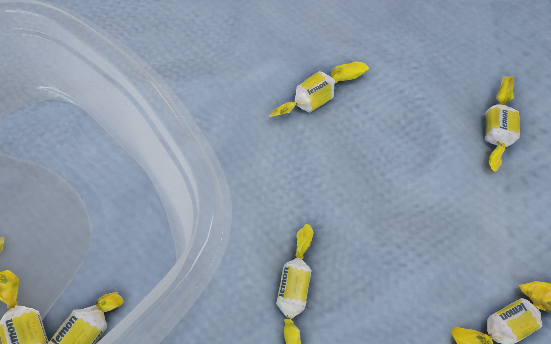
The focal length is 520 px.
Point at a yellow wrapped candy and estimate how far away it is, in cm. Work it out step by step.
Pixel: (84, 325)
Edges: (73, 310), (102, 333)
Apparent span = sqrt((102 - 73)^2 + (333 - 310)^2) = 37 px
Physical span ≈ 1.6 cm
Distance = focal length * physical span / apparent span = 520 * 1.6 / 37 = 22.5 cm
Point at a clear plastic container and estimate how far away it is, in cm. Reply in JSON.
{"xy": [52, 38], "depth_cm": 23.5}
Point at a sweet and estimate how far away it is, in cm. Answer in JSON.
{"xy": [501, 123], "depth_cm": 27.0}
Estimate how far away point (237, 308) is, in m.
0.234
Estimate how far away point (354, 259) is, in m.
0.245
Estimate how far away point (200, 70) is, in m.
0.282
